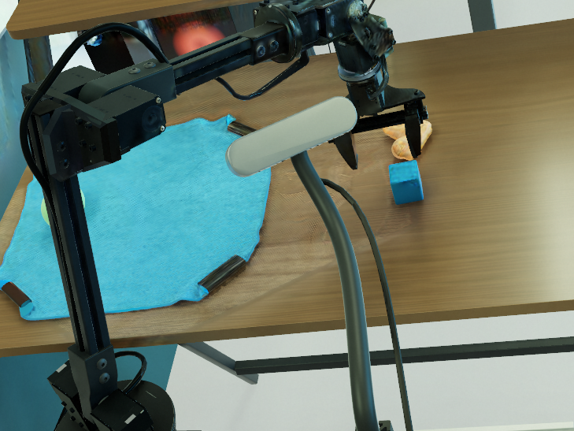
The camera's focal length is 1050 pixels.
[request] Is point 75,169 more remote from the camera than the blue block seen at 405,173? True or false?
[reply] False.
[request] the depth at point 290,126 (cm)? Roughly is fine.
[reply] 68 cm.
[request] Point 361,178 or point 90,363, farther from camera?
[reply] Point 361,178.
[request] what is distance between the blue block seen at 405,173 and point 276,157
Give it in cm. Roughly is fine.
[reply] 37 cm.
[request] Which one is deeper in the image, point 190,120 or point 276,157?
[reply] Point 190,120.
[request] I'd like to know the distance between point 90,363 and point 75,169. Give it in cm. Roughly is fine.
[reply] 16 cm.
